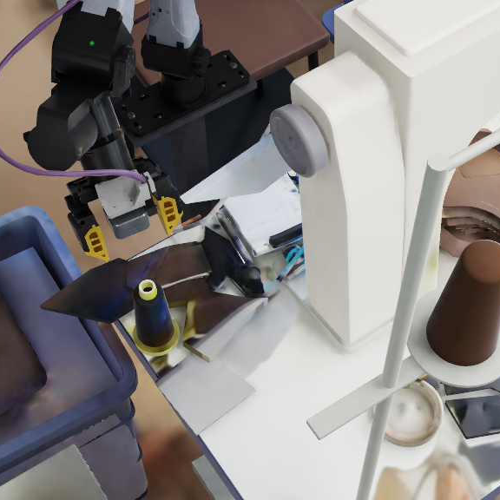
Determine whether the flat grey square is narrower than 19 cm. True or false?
True.

